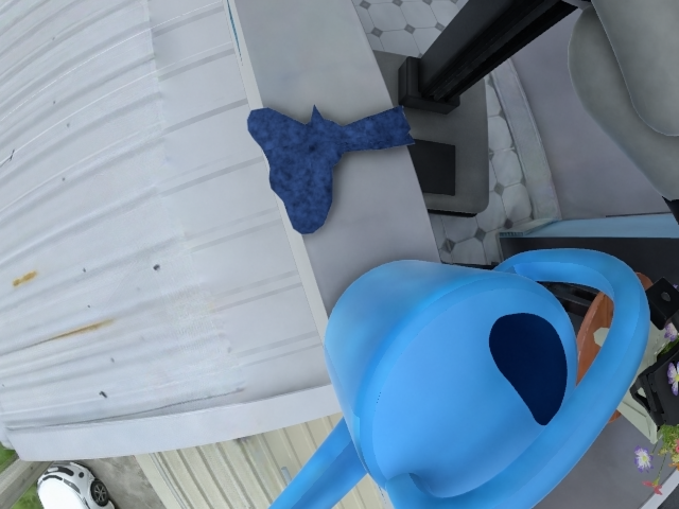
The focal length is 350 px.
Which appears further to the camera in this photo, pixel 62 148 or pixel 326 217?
pixel 62 148

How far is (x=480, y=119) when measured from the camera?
94.8cm

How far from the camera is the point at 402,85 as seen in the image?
860 millimetres

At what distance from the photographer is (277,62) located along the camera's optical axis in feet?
0.809

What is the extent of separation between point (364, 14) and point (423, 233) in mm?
1186

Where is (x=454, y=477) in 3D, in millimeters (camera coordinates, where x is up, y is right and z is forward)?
(-107, 55, 137)

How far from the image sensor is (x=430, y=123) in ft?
3.025

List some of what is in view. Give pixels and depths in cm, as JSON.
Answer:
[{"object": "dark blue cloth", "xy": [290, 170], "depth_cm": 24.7}, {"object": "blue watering can", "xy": [466, 347], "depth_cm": 13.4}]

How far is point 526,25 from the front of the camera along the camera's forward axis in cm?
44.6

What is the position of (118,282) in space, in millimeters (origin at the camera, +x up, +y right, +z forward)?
(-105, -827, 1117)

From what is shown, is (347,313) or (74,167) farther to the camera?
(74,167)

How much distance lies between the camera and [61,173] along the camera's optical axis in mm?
1052

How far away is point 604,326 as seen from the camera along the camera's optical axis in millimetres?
457

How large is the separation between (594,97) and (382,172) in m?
0.177

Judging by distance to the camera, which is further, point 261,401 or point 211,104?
point 261,401

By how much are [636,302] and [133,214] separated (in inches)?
52.63

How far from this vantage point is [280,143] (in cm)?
24.3

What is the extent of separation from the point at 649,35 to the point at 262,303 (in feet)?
3.878
